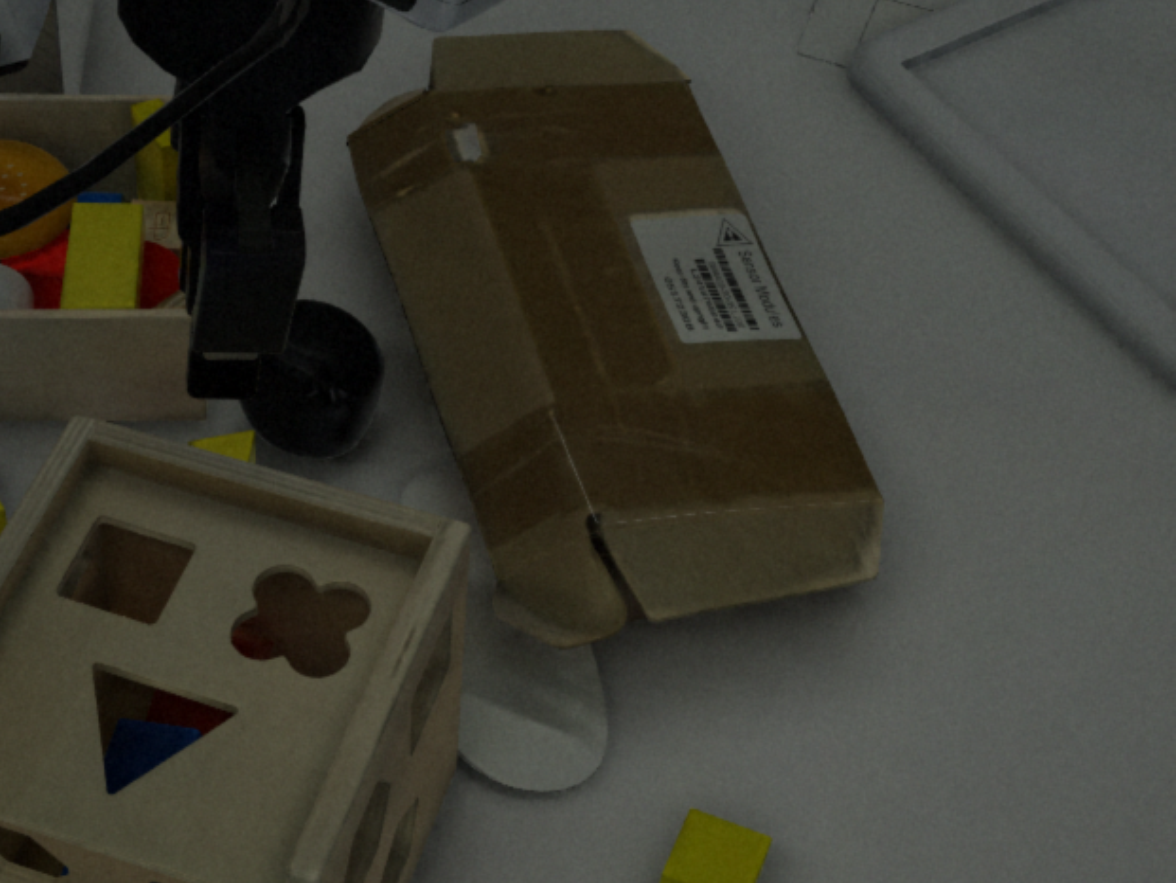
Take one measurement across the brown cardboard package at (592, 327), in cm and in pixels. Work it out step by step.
Physical span ≈ 15.4 cm
Endpoints: (426, 381), (774, 270)
Span in pixels = √((774 − 426)² + (381 − 270)²) = 365 px
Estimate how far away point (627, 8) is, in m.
1.15
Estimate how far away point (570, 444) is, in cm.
88.8
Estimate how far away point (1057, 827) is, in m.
0.86
